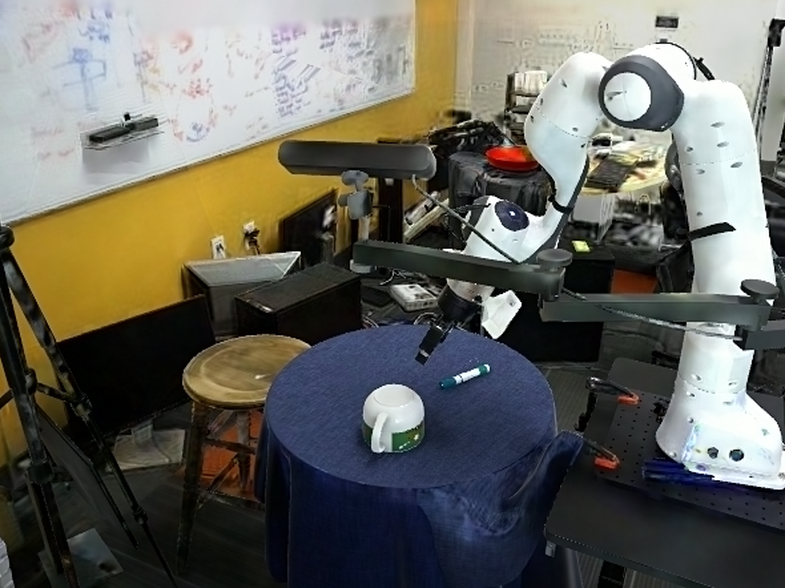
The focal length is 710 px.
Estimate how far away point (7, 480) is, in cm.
222.7
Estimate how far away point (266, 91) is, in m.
3.029
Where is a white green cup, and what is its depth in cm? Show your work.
Location: (397, 402)
Endpoints: (393, 384), (393, 451)
Span in the image = 451 − 384 = 67 px
True span ≈ 12.7 cm
Depth = focal length × true span ÷ span in the image = 710 × 12.7 ÷ 67 = 134.6 cm
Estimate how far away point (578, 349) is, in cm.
299.2
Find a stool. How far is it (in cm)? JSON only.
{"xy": [245, 378], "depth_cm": 180.9}
